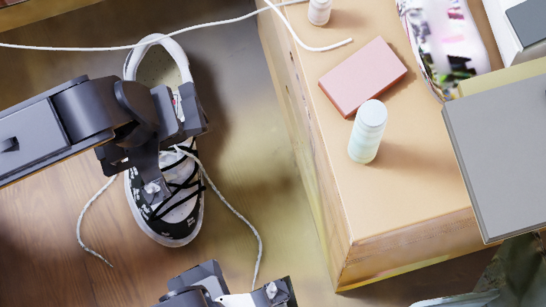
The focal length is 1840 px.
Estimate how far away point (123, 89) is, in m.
2.11
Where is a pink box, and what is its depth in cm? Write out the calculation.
Pixel: (368, 65)
Edges: (330, 100), (394, 53)
Span in pixels = sqrt((394 - 330)^2 + (100 - 53)^2) = 79 px
Actual span ≈ 8.7 cm
Distance from the camera = focal length * actual span / span in pixels = 1840 * 8.7 / 79 = 202.6 cm
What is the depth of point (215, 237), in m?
2.45
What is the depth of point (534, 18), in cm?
193.3
